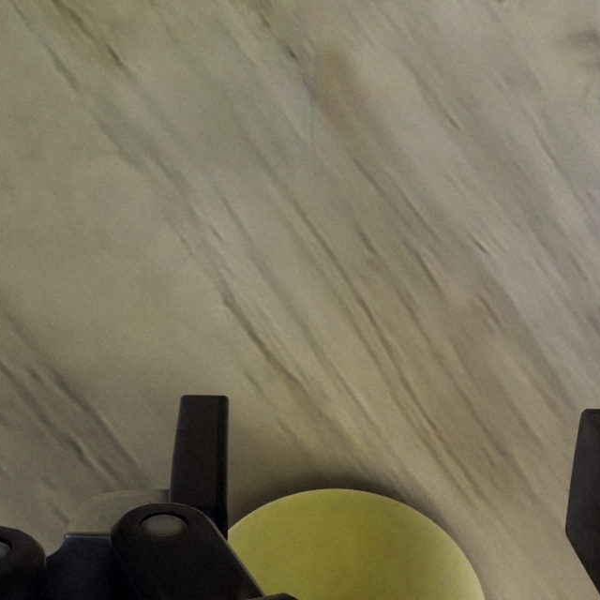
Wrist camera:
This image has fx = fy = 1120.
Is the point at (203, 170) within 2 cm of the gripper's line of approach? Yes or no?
No.
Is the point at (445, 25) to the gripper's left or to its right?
Right.
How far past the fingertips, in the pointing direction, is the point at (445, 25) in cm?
12.9 cm.
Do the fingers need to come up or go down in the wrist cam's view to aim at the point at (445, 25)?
Up.
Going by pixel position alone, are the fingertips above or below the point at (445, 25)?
Below.
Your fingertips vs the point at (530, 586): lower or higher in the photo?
Higher.
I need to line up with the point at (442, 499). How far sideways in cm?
Right 3.5 cm.
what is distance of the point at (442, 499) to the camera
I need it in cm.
32.3 cm.
